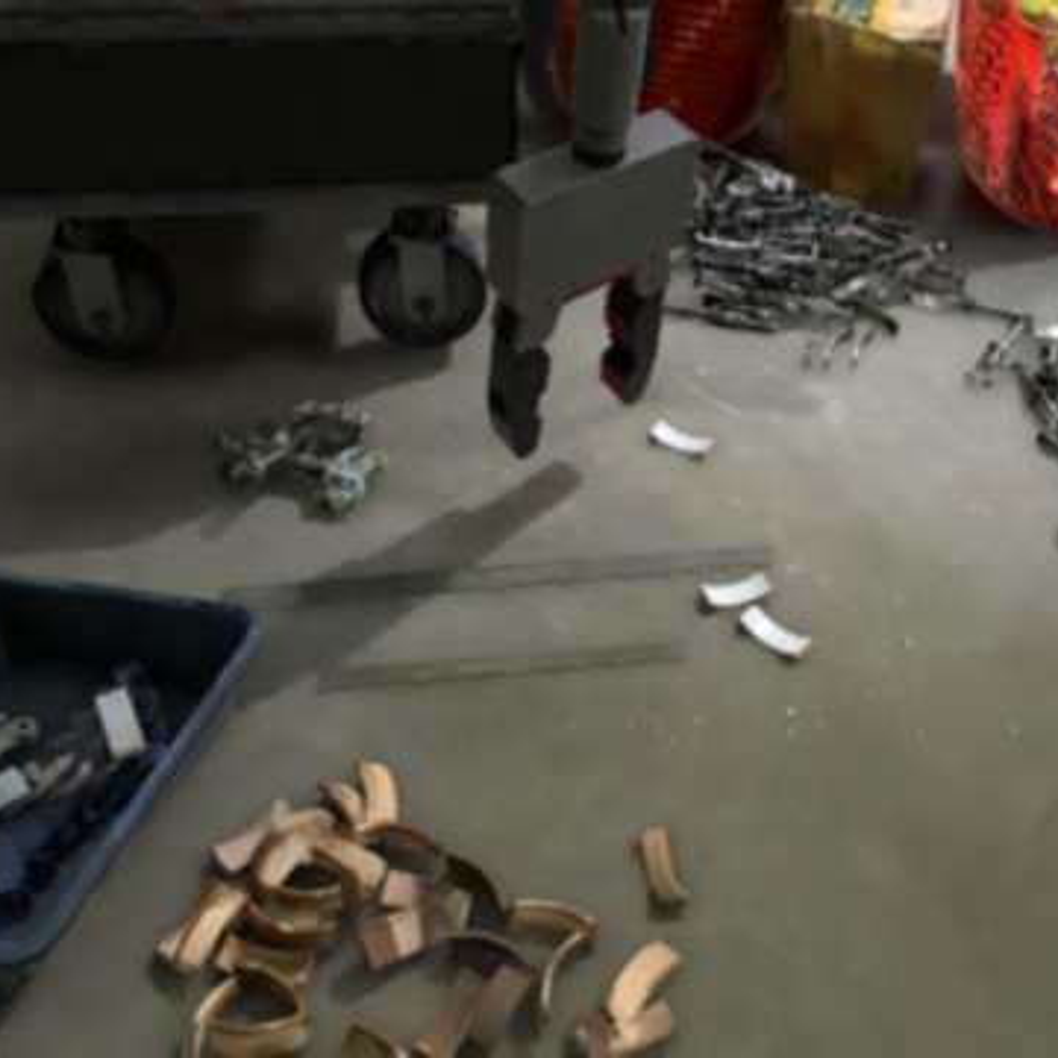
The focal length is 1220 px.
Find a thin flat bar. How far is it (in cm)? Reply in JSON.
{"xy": [630, 653], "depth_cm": 103.6}
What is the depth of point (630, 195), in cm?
95.4
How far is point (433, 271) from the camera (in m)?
1.250
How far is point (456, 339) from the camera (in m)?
1.331
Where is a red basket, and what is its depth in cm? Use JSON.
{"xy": [1035, 163], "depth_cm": 149.4}
